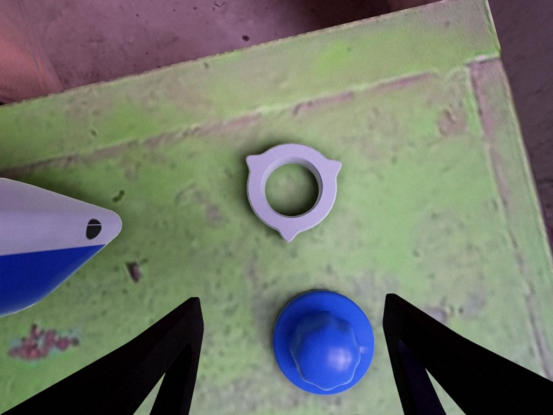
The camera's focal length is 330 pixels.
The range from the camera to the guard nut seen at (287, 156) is 17.7 cm.
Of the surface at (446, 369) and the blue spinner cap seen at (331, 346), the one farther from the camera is the blue spinner cap seen at (331, 346).
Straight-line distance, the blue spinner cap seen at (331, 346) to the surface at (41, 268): 13.0 cm.
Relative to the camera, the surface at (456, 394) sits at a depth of 6.7 cm.
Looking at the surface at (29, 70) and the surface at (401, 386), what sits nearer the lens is the surface at (401, 386).
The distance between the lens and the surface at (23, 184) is 14.3 cm.
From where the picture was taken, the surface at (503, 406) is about 5.3 cm away.
